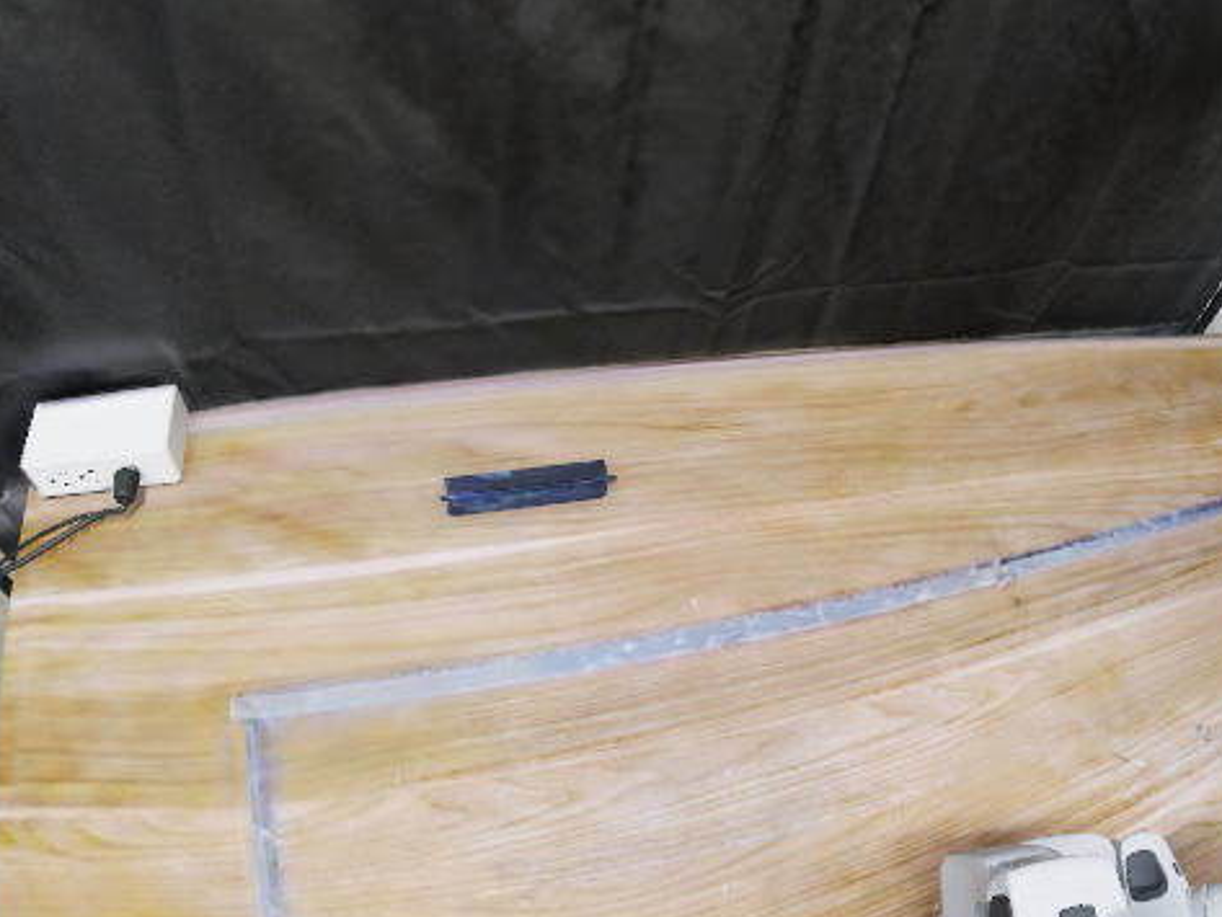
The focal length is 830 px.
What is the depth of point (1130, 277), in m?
0.882
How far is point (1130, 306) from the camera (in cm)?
93.1
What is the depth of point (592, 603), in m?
0.605
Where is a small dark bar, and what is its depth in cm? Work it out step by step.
Location: (484, 497)
Edges: (439, 498), (617, 477)
Size in the image = √((617 - 439)² + (498 - 477)²) = 179 px
True size ≈ 14.0 cm
Distance = focal length × true size / size in the image = 830 × 14.0 / 179 = 64.9 cm
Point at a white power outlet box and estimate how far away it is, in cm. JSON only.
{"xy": [73, 435], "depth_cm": 54.2}
